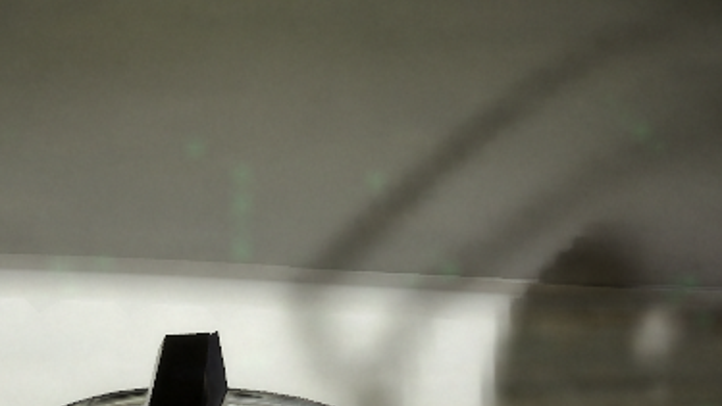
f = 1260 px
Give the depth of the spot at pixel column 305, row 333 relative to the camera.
0.289 m
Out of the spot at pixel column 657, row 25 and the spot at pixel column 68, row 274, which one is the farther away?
the spot at pixel column 657, row 25
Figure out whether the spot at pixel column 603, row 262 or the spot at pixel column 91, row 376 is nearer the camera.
the spot at pixel column 91, row 376
